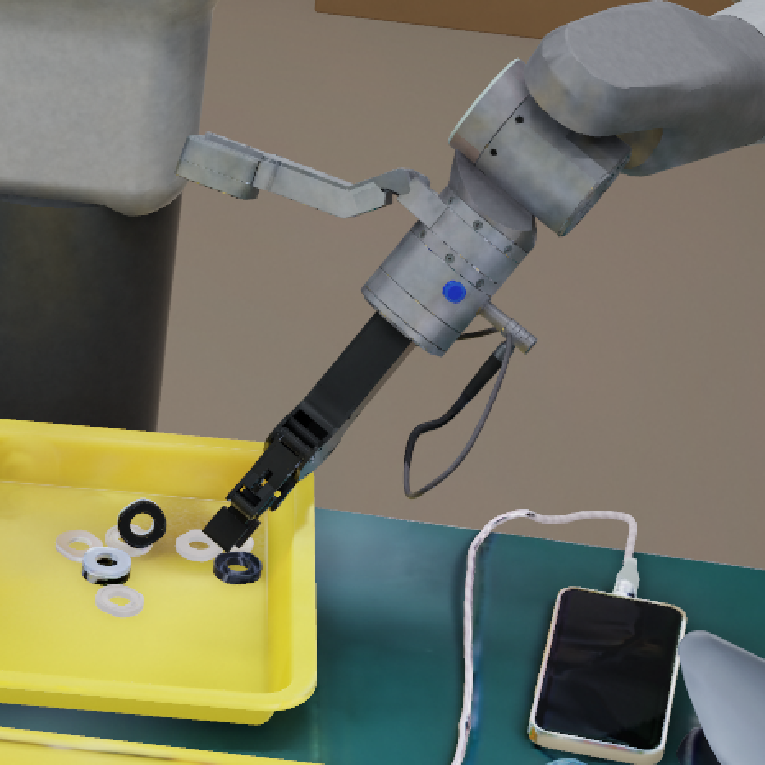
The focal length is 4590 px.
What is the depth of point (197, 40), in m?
2.628
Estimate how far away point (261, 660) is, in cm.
252.9
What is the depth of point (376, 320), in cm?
243.1
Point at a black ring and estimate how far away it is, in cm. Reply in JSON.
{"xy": [248, 575], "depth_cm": 258.6}
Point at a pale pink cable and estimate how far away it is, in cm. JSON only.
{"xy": [481, 537], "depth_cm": 264.6}
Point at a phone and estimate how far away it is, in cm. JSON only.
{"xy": [598, 701], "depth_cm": 251.2}
